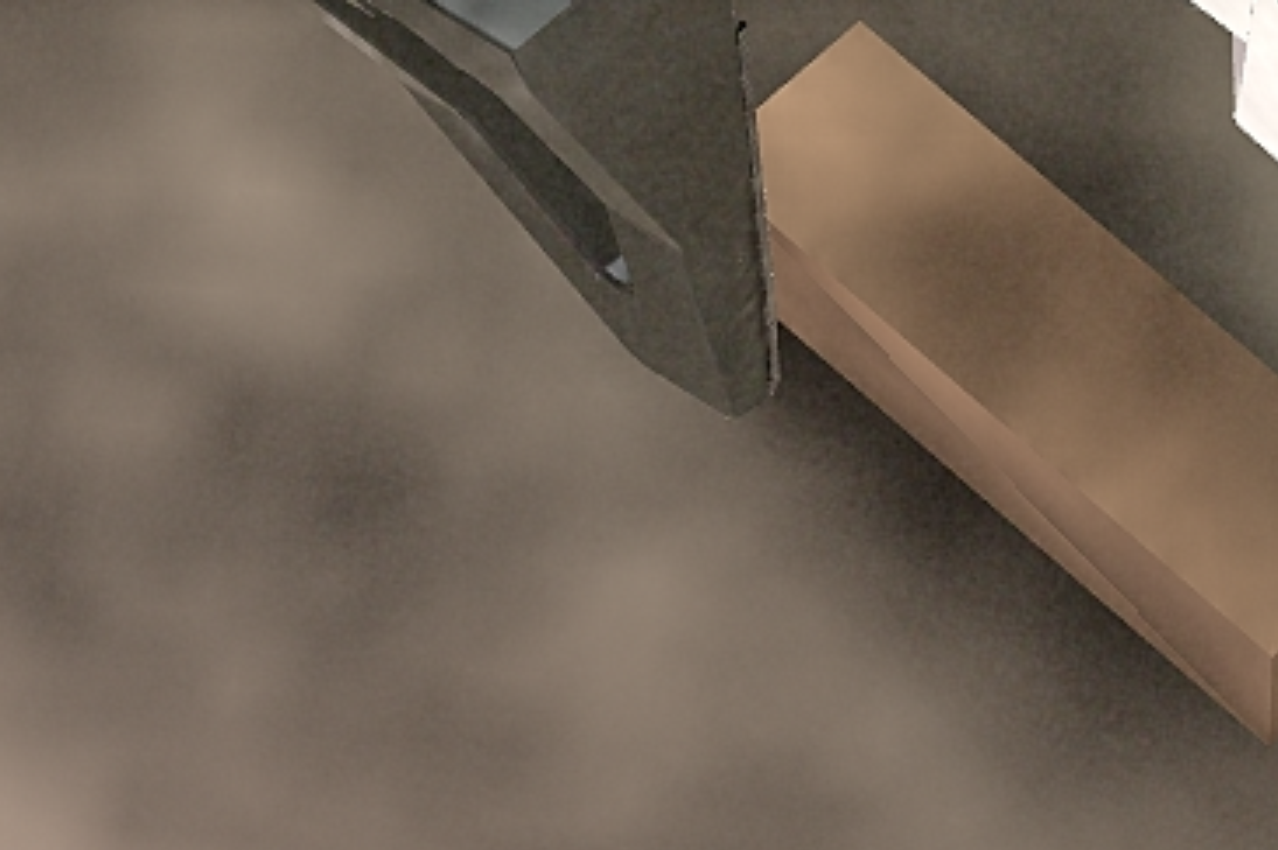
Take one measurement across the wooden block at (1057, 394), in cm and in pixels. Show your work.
Real size ≈ 2.6 cm
Edges: (975, 489), (1160, 276)
Size in pixels = √((1160 - 975)² + (489 - 276)²) = 282 px
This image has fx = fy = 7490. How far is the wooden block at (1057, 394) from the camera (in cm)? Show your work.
Depth = focal length · real size / size in pixels = 7490 · 2.6 / 282 = 69.1 cm
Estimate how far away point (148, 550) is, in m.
0.66
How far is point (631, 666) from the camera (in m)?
0.65
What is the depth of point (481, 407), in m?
0.67
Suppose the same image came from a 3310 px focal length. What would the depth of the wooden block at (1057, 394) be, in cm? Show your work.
Depth = focal length · real size / size in pixels = 3310 · 2.6 / 282 = 30.5 cm
